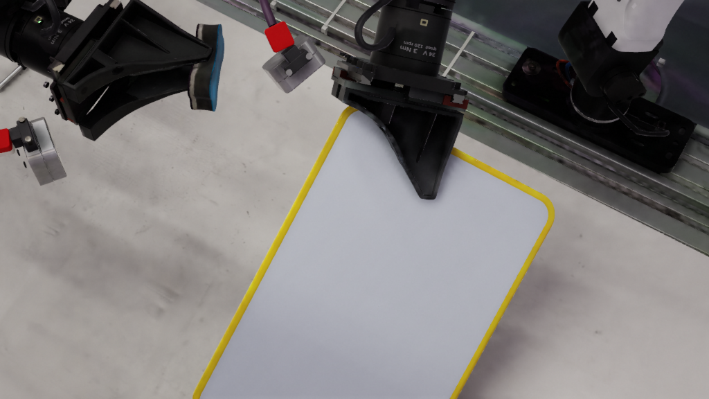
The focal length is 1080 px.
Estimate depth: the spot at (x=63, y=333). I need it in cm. 103.5 centimeters
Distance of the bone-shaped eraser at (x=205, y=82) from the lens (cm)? 88.4 centimeters
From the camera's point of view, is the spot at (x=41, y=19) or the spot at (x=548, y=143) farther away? the spot at (x=548, y=143)
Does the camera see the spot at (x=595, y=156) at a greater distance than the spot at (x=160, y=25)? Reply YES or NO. YES
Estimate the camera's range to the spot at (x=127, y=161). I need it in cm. 113.2 centimeters
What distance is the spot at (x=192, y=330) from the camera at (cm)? 103.8 centimeters
